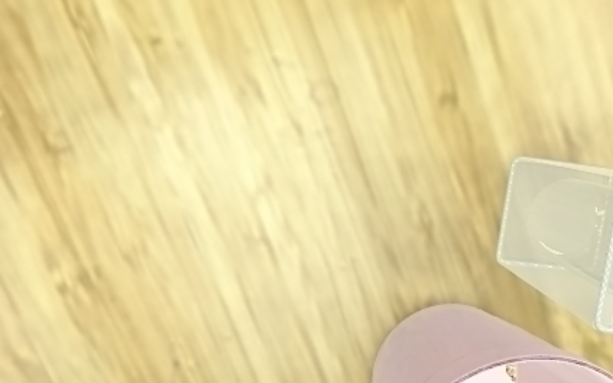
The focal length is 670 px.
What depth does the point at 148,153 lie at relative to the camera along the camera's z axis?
222 millimetres

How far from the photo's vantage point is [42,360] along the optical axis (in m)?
0.229

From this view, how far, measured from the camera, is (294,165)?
22.5 cm

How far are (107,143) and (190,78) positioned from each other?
0.109ft

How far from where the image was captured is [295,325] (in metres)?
0.232

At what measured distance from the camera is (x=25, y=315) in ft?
0.744

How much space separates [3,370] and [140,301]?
0.049 metres

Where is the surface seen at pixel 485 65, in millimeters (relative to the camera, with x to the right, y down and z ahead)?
(61, -43, 224)

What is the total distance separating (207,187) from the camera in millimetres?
224

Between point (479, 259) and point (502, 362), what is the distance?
83 millimetres

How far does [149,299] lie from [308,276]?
0.053m

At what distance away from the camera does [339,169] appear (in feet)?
0.741

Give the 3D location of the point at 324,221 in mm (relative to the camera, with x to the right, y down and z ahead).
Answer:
(6, 10, 228)

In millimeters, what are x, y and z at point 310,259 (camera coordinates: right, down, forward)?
(2, 23, 229)

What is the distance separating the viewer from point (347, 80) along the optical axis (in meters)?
0.222

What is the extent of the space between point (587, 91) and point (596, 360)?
0.100 metres

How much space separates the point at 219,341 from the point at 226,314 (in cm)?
1.0

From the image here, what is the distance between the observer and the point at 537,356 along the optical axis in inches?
5.99
